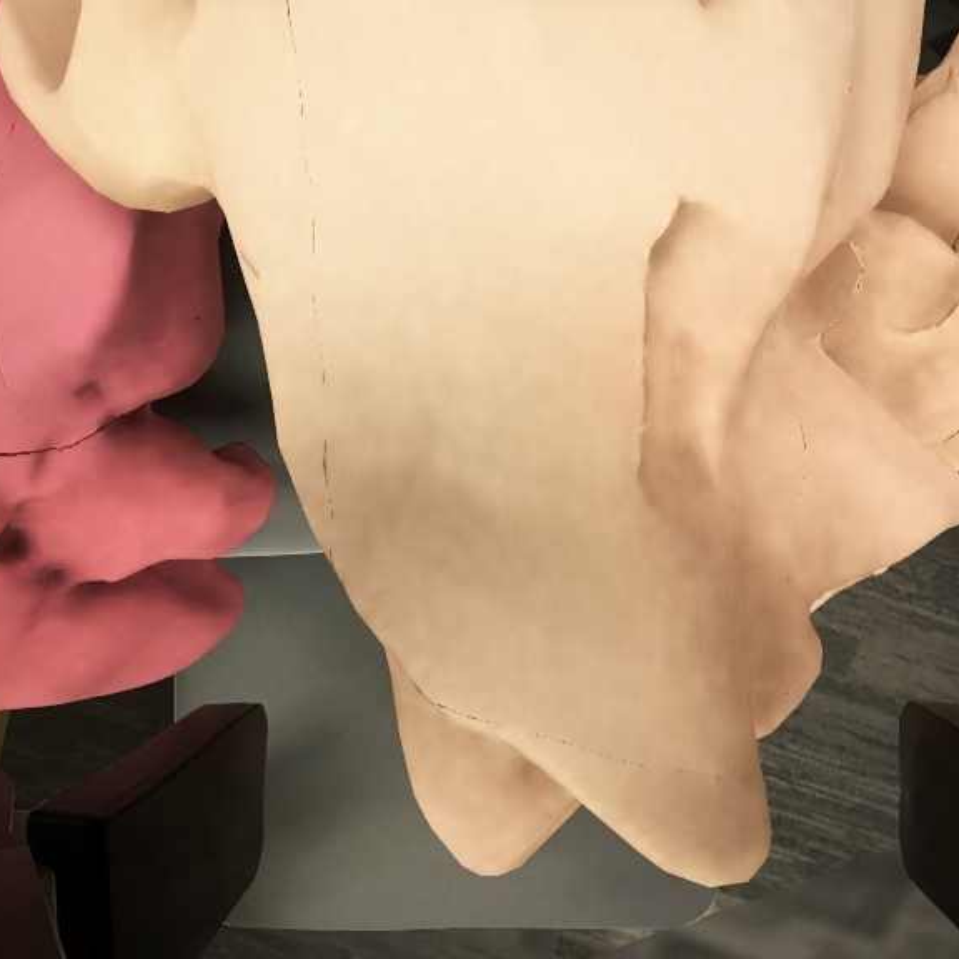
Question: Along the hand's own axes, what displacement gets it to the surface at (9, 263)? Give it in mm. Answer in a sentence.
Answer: The TCP reaches the surface at (9, 263) after a tool-frame translation of 97 mm left, 75 mm up and 22 mm forward.

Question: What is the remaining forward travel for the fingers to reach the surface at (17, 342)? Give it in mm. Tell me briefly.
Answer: 27 mm.

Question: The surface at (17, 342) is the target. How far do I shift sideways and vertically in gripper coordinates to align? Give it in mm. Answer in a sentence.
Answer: It's 99 mm left and 63 mm up in the gripper's frame.

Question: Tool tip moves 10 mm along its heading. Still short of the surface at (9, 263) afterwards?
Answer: Yes.

